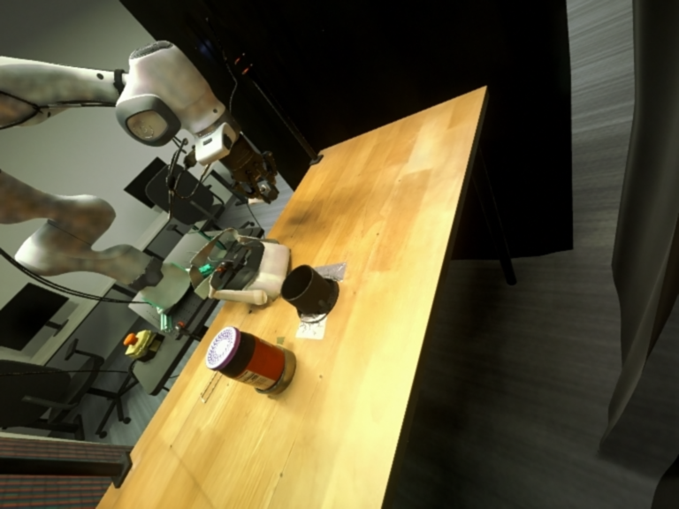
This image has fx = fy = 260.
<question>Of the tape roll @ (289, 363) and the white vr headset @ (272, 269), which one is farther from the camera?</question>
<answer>the white vr headset</answer>
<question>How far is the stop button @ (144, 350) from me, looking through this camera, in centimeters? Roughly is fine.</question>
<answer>approximately 82 centimeters</answer>
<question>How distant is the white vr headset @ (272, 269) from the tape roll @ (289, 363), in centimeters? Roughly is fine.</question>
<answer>approximately 24 centimeters</answer>
